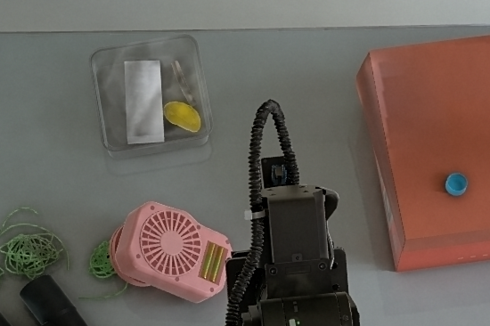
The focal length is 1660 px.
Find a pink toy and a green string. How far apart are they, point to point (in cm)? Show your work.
Pink toy: at (165, 248), depth ~ 165.5 cm
Green string: at (26, 237), depth ~ 171.9 cm
Difference in the image plane ~ 14.9 cm
Depth difference = 171.9 - 165.5 = 6.4 cm
Straight-line distance = sqrt(difference in the image plane**2 + depth difference**2) = sqrt(14.9**2 + 6.4**2) = 16.2 cm
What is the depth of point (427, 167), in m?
1.648
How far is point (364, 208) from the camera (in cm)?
175.7
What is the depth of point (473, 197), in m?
1.638
